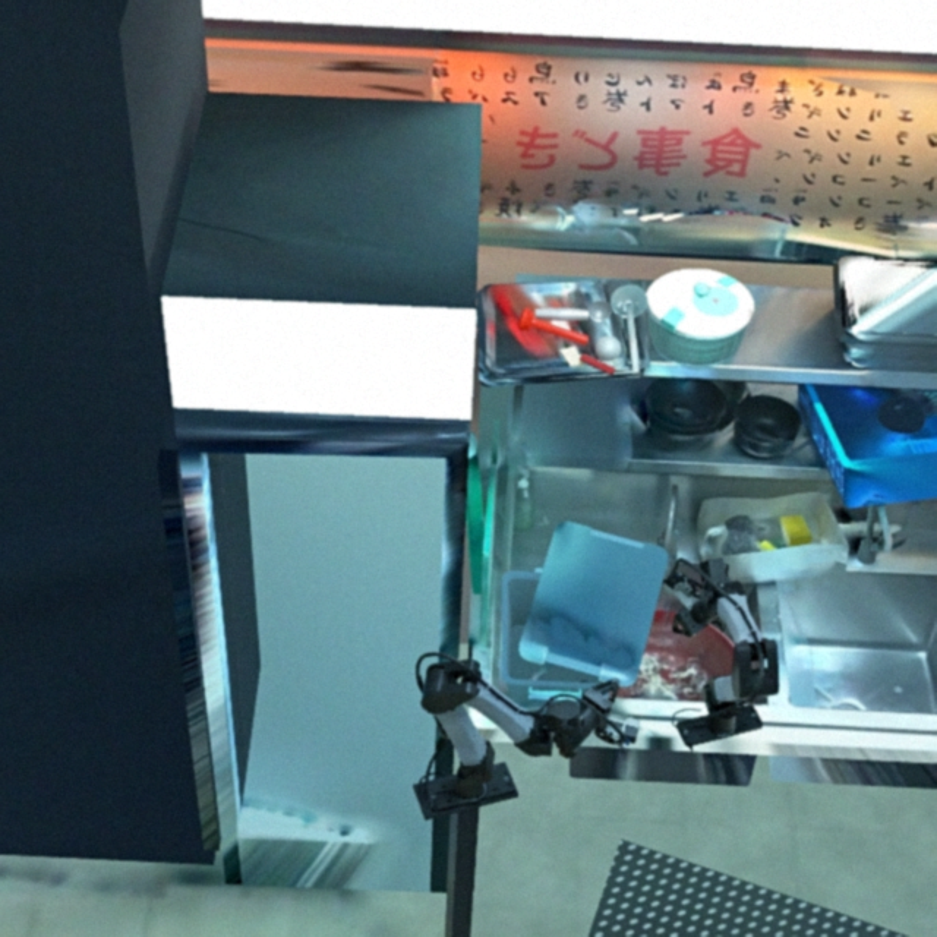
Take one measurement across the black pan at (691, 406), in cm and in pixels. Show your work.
Real size ≈ 19.1 cm
Edges: (645, 404), (727, 408)
Size in the image = √((727 - 645)² + (408 - 404)²) = 82 px
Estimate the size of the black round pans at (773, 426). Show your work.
Real size ≈ 16.8 cm
Edges: (733, 426), (800, 426)
Size in the image = 800 - 733 = 67 px
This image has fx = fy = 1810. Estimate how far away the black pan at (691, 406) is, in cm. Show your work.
Depth = focal length × real size / size in the image = 1810 × 19.1 / 82 = 421.6 cm
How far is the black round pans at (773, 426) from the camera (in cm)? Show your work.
Depth = focal length × real size / size in the image = 1810 × 16.8 / 67 = 453.9 cm
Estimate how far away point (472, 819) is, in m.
4.172
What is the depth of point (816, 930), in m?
4.827
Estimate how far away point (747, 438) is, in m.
4.247
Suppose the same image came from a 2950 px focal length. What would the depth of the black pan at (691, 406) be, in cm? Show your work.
Depth = focal length × real size / size in the image = 2950 × 19.1 / 82 = 687.1 cm
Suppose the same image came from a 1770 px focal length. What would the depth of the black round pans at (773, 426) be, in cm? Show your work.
Depth = focal length × real size / size in the image = 1770 × 16.8 / 67 = 443.8 cm
